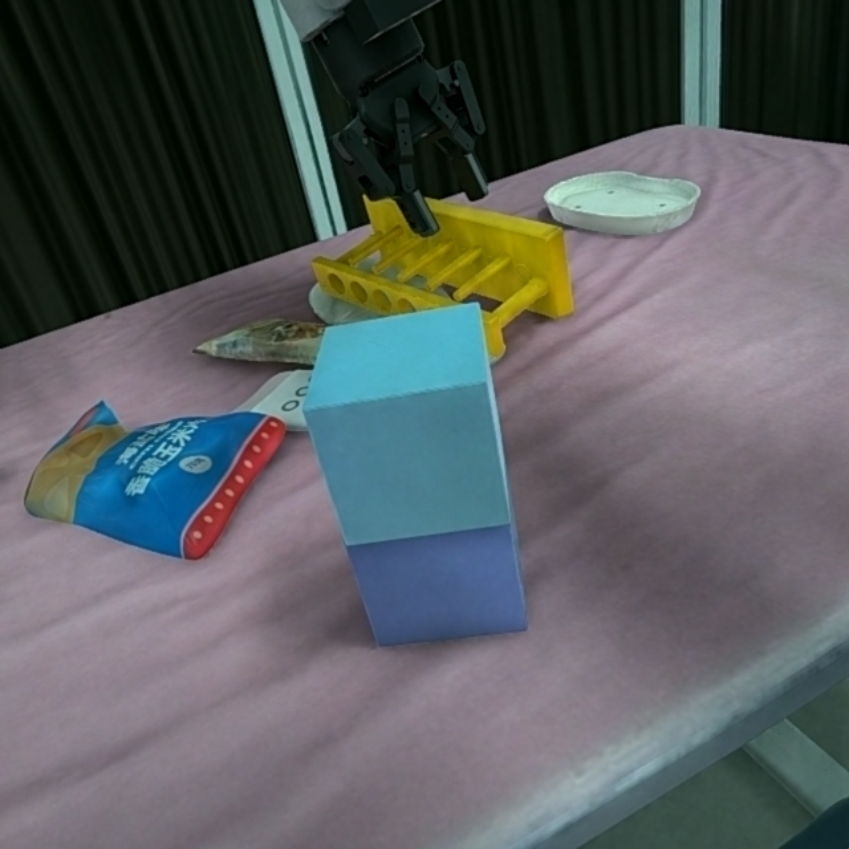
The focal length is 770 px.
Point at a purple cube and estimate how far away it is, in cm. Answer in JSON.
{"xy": [463, 571], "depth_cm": 33.6}
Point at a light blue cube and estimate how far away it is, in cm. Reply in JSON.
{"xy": [370, 390], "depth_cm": 29.1}
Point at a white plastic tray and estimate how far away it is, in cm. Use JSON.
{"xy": [589, 196], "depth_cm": 82.4}
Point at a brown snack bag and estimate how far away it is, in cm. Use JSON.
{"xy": [276, 346], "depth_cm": 61.4}
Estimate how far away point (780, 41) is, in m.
1.186
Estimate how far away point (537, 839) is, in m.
0.281
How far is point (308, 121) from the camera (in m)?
1.263
